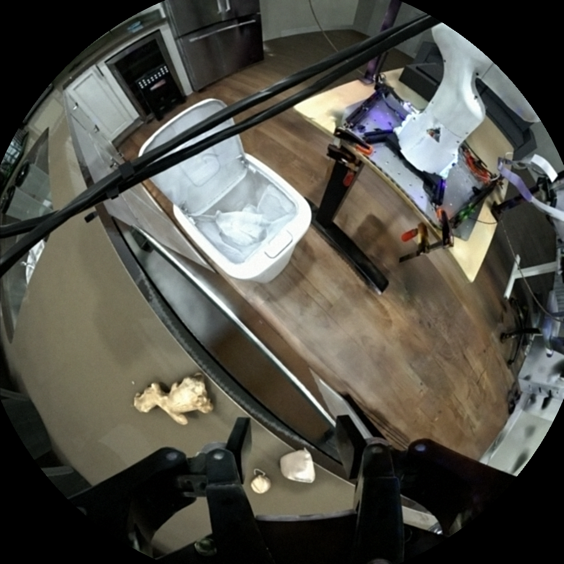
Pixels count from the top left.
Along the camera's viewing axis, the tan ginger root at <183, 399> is 16 centimetres out.
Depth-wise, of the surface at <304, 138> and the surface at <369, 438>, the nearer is the surface at <369, 438>.
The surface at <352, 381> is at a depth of 106 centimetres.
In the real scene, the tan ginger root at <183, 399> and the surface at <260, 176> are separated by 67 centimetres, point to point.
